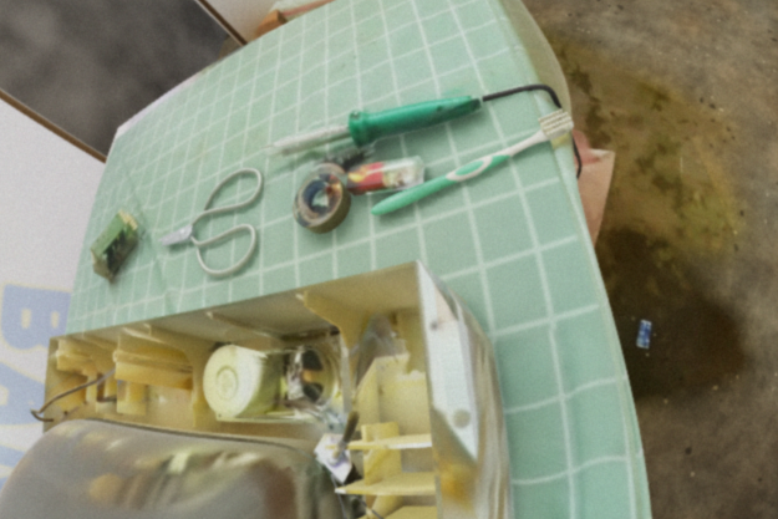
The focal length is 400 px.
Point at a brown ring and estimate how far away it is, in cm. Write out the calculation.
Position in the image: (328, 207)
Endpoints: (300, 225), (342, 183)
Span in the image = √((342 - 300)² + (225 - 183)²) = 59 px
Physical span ≈ 5.6 cm
Distance from the camera = focal length · physical span / span in the image = 400 · 5.6 / 59 = 38.0 cm
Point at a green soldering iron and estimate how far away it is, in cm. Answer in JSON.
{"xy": [437, 113], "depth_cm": 34.9}
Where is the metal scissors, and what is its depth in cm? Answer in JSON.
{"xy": [176, 238], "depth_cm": 47.8}
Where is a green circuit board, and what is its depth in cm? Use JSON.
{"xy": [127, 228], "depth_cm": 53.0}
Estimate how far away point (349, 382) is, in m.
0.295
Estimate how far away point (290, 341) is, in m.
0.334
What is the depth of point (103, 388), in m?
0.392
